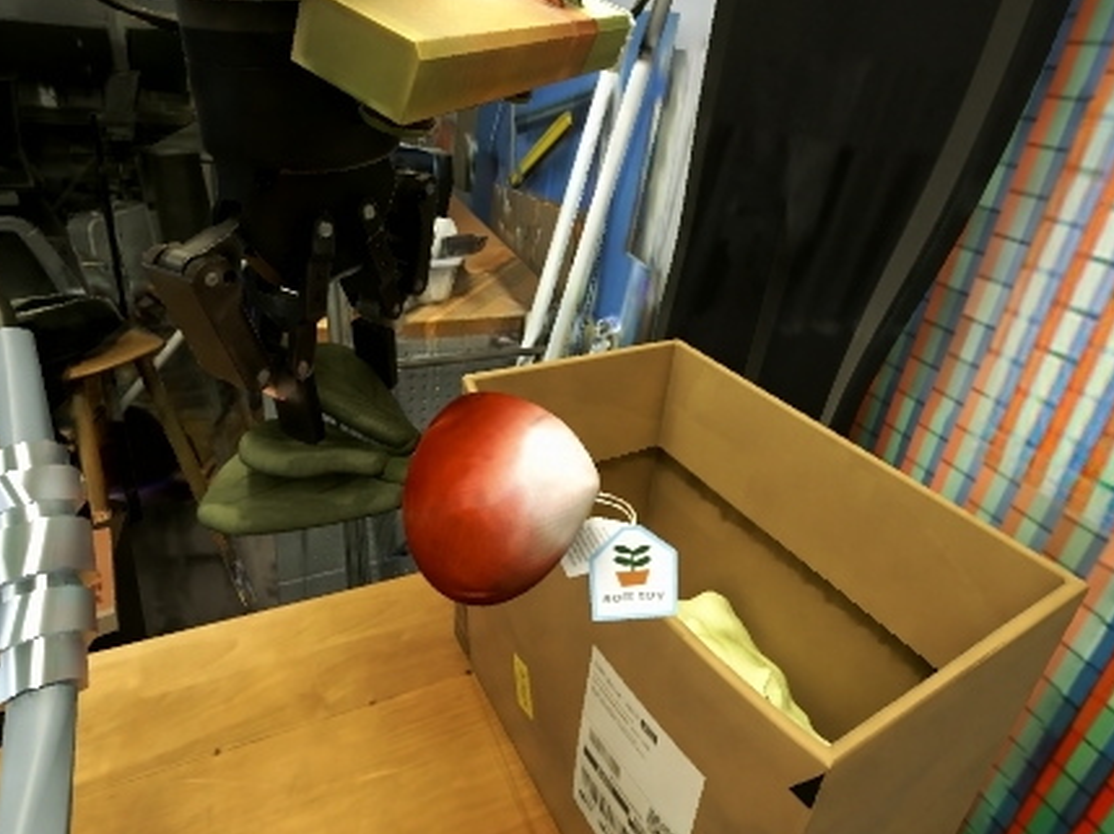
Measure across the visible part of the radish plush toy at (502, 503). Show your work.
True size ~ 19.3 cm
Endpoints: (252, 430), (677, 555)
Size in the image = sqrt((677 - 252)**2 + (555 - 430)**2) = 443 px
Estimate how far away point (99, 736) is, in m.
0.60
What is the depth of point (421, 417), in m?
1.40
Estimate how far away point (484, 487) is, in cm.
23.9
